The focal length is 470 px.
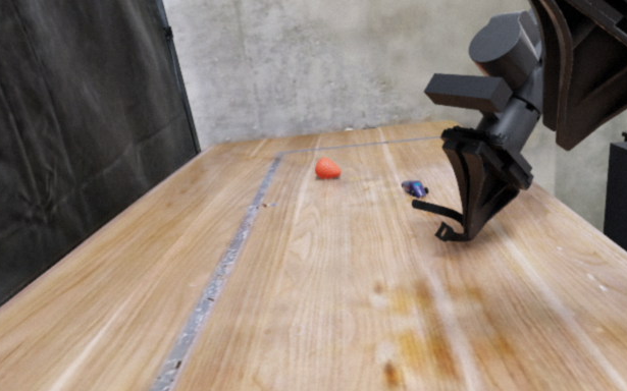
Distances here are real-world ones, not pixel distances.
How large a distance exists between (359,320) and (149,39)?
1.003 m

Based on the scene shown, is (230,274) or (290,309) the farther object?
(230,274)

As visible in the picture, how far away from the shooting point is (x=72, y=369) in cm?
43.4

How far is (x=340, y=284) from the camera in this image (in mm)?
528

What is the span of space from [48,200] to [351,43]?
94.9cm

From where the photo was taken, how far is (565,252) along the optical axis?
54.0 centimetres

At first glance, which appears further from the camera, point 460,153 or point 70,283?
point 70,283

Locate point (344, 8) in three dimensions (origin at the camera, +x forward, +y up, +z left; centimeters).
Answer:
(133.1, 52.6, -8.6)

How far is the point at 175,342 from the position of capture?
1.495 ft

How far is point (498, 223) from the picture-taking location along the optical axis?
0.638 metres

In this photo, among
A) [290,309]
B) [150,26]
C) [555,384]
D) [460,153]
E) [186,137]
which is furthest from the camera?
[186,137]

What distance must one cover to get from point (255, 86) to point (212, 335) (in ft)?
3.469

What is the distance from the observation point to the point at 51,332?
19.70 inches

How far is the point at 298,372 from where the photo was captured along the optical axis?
394mm

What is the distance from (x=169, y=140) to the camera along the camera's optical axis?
4.020 ft

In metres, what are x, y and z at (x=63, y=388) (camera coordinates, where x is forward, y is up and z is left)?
(0.409, -0.167, 0.216)

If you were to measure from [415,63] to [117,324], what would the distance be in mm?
1120
